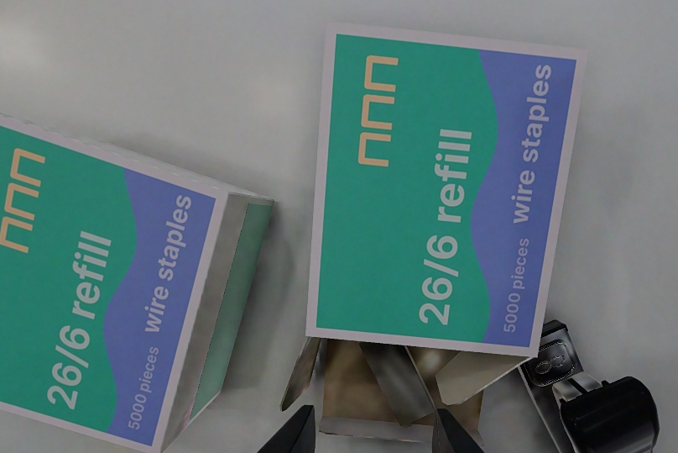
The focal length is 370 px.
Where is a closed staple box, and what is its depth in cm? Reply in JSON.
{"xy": [127, 275], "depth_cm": 8.1}
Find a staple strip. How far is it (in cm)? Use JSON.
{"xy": [405, 394], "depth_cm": 11.4}
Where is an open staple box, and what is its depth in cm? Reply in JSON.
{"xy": [483, 208], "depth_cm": 7.9}
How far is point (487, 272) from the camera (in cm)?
8.1
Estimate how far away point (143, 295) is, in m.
0.082
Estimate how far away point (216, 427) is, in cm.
12.4
